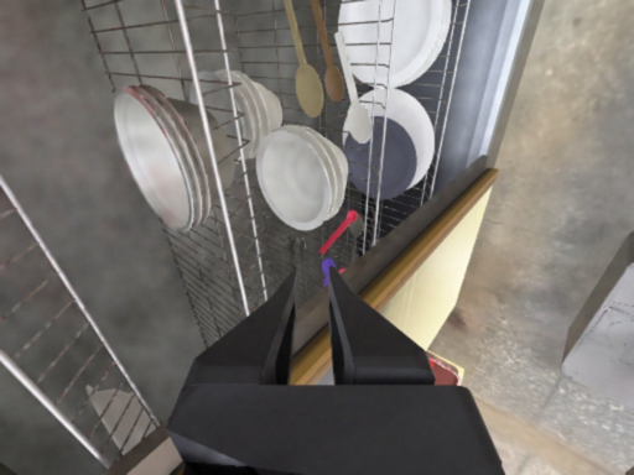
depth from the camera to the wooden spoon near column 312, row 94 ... 53.5cm.
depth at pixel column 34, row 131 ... 43.2cm.
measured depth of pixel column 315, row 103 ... 53.8cm.
